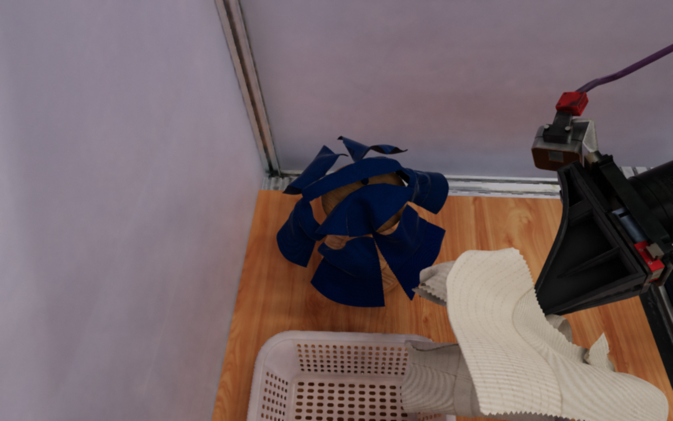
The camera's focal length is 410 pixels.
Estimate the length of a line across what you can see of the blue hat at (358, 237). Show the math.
True size ≈ 26.4 cm
Edges: (346, 305), (376, 144)
Size in pixels = √((376 − 346)² + (305 − 144)²) = 164 px
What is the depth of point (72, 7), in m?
0.304
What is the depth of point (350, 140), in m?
0.663
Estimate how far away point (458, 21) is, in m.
0.609
